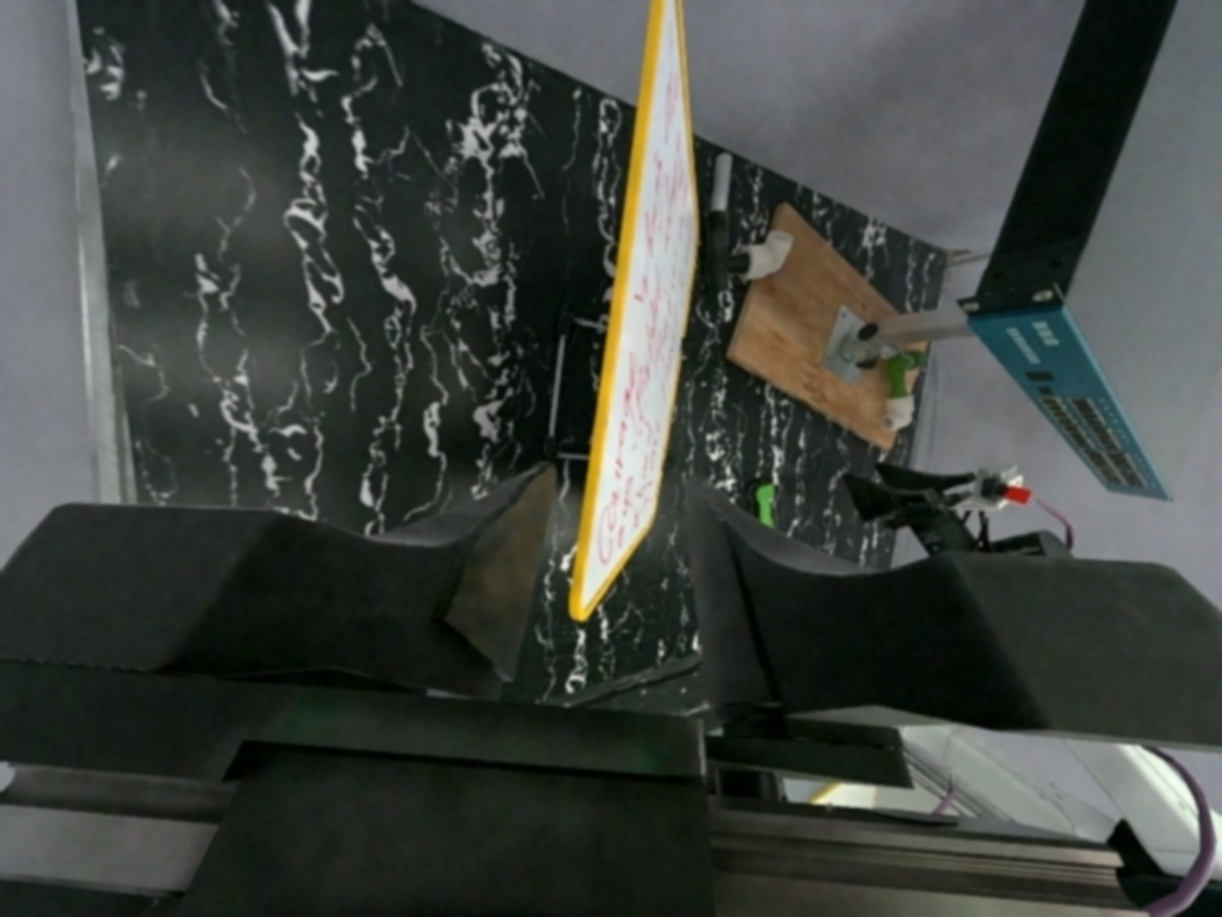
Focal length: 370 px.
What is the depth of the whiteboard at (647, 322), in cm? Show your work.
Actual size: about 35.8 cm
Edges: (612, 580), (684, 53)
Apparent size = sqrt((684 - 612)^2 + (580 - 53)^2) = 532 px
Distance from the camera = focal length * actual size / apparent size = 370 * 35.8 / 532 = 24.9 cm
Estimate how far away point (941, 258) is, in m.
0.697
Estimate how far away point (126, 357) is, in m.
0.264
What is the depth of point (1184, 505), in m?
0.496
